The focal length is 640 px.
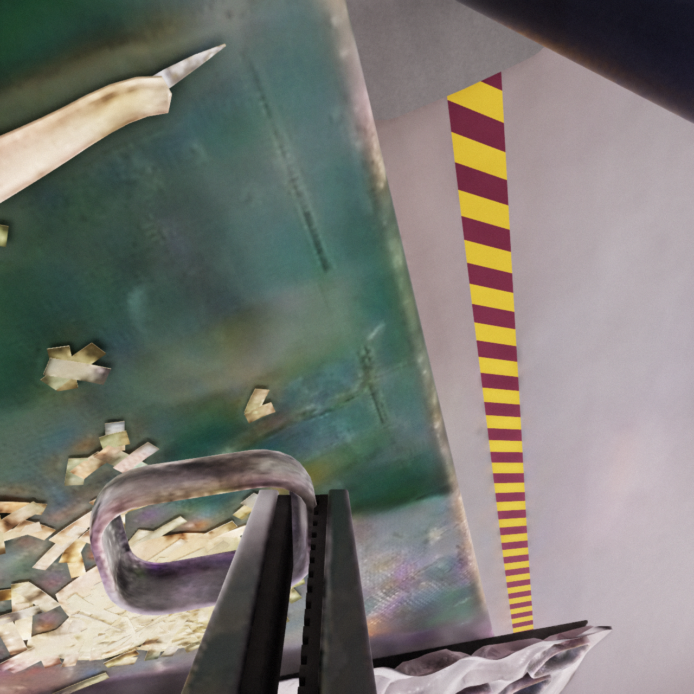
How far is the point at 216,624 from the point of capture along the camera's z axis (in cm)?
10.8

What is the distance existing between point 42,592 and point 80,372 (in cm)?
10.5

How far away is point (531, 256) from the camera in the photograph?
4.307ft

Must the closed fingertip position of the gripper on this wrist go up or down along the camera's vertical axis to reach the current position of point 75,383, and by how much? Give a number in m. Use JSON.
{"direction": "up", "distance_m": 0.034}

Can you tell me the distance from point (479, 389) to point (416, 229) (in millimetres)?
530

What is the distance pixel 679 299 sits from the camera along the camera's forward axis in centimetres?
161.3

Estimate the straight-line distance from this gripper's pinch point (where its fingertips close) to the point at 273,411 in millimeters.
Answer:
71

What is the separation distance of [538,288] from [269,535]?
4.367 feet

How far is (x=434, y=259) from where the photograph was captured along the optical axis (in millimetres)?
1219

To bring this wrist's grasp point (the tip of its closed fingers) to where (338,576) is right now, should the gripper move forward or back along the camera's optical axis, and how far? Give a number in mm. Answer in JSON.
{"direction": "back", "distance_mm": 31}

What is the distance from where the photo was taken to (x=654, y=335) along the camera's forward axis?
167.5cm

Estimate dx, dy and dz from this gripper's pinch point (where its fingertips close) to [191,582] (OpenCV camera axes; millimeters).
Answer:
(-28, 14, 9)

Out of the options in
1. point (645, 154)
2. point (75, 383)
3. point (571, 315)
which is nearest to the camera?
point (75, 383)

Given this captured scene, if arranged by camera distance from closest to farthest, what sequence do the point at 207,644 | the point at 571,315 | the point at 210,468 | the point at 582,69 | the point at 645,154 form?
the point at 207,644 → the point at 210,468 → the point at 582,69 → the point at 645,154 → the point at 571,315

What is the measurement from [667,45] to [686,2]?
0.093 ft

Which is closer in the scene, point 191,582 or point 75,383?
point 191,582

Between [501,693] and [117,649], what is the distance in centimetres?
34.8

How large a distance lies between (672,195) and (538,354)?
447 millimetres

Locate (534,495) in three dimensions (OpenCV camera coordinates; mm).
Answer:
(587, 463, 2006)

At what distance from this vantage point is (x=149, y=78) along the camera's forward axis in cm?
13.3

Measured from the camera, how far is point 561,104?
1100 millimetres

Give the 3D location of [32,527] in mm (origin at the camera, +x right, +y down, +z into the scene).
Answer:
(-103, 59, 209)

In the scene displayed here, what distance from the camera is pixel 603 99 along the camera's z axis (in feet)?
3.697

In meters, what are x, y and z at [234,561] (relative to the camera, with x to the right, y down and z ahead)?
(-0.022, 0.042, 0.124)

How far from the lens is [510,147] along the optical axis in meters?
1.117

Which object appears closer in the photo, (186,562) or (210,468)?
(210,468)

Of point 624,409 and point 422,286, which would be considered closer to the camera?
point 422,286
